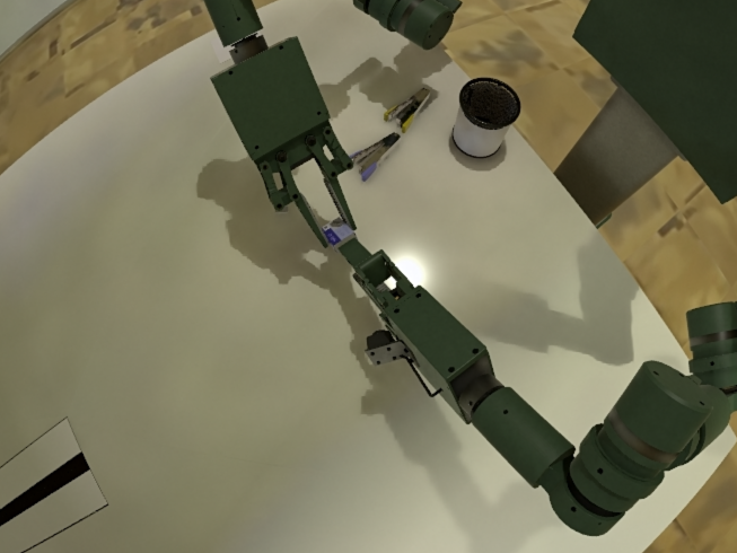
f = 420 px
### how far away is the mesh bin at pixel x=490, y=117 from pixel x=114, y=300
26.3 inches.

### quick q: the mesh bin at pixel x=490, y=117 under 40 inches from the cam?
Yes.

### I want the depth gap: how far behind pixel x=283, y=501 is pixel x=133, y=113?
6.5 inches.

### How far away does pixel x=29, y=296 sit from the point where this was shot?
23.3 inches.

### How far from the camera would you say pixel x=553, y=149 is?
70.4 inches.

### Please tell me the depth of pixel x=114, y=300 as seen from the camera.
23.1 inches.

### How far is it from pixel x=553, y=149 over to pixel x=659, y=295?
33.6 inches.

